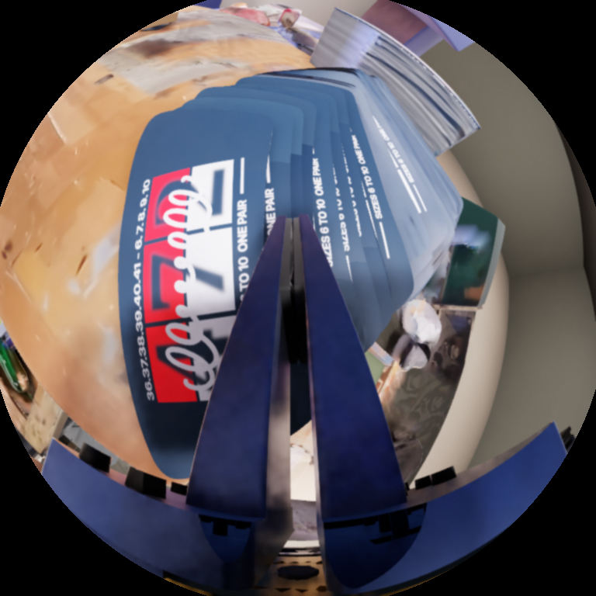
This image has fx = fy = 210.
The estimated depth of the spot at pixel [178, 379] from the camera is 8.4 cm.
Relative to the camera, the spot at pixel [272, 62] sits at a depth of 14.2 cm.
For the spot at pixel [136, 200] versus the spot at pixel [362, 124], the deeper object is the spot at pixel [362, 124].
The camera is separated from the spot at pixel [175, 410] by 8.2 cm.
